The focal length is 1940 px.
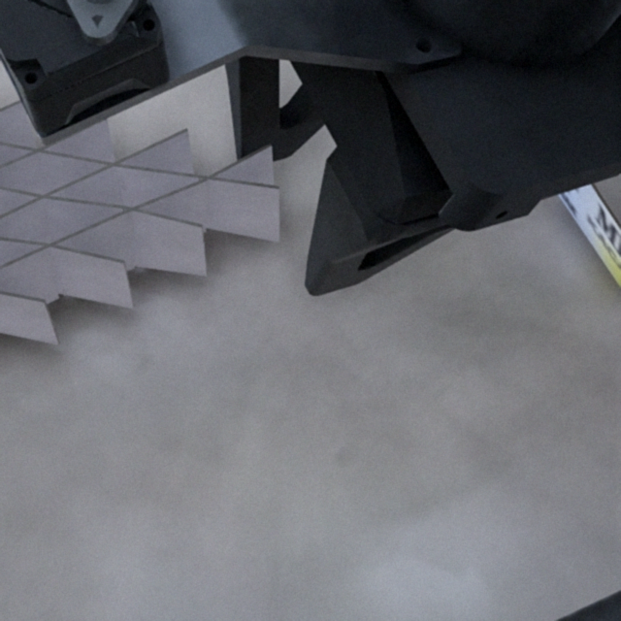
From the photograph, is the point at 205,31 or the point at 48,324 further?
the point at 48,324

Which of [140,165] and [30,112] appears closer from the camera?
[30,112]

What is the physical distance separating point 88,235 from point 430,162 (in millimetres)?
109

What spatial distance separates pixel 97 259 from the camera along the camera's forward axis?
441 mm

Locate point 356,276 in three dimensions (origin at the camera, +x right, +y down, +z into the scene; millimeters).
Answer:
(10, -8, 440)

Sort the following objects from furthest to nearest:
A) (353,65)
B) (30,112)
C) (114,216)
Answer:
(114,216) > (353,65) > (30,112)

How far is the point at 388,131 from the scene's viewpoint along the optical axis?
0.363 meters

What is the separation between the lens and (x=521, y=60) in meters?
0.360

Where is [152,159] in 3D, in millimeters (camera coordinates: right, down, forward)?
(-37, -35, 456)

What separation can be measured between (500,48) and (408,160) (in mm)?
27

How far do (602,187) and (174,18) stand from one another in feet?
0.569

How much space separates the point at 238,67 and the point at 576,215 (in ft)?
0.346

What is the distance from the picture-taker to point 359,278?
0.445 m

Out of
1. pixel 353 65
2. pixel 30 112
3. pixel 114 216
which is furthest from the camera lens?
pixel 114 216

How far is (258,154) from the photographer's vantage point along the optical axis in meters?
0.451

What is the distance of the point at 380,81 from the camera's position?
364mm

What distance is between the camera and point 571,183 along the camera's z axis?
0.357 m

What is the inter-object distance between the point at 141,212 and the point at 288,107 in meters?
0.042

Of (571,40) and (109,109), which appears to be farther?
(571,40)

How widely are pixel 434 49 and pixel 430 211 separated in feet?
0.111

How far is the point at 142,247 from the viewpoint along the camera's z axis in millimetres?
461

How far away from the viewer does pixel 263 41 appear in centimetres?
33.7

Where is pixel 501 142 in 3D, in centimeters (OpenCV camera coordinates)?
(3.4, -3.0, 35.0)
